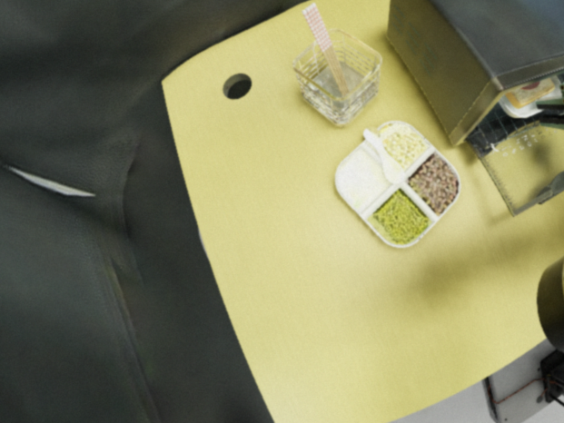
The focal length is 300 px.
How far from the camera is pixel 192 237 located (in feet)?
4.063

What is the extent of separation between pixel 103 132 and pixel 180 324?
0.593 metres

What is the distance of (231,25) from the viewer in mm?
519

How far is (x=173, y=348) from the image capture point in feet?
2.439

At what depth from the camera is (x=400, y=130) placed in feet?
1.408

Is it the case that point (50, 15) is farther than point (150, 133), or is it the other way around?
point (150, 133)

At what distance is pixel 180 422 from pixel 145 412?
0.133m

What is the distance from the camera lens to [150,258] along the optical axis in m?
0.865

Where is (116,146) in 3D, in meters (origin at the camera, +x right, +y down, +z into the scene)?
(-0.401, -0.155, 0.631)

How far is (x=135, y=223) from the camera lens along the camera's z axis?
875 mm

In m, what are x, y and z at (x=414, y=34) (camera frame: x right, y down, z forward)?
(0.196, -0.261, 0.355)

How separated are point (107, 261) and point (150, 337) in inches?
8.74

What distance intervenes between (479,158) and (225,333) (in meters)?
1.043

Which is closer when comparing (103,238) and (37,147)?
(37,147)

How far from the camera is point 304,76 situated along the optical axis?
0.388 metres

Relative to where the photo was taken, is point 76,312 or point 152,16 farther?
point 76,312

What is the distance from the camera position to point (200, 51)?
559mm
